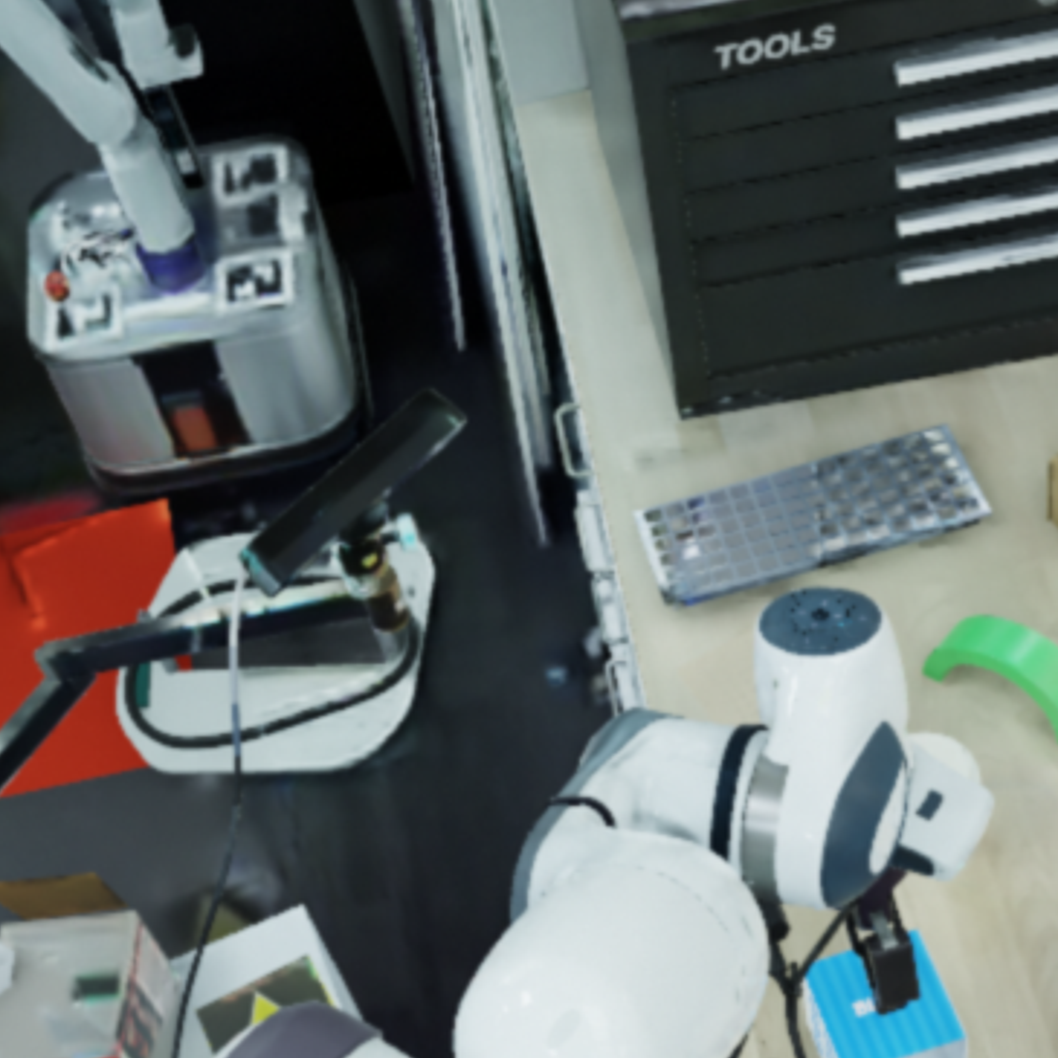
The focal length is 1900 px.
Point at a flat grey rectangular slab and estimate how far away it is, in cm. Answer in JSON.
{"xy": [772, 546], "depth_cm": 170.9}
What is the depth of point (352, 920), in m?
2.62
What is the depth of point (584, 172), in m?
2.09
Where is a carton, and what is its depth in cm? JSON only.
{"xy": [65, 1007], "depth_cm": 173.0}
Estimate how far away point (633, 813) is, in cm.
106.2
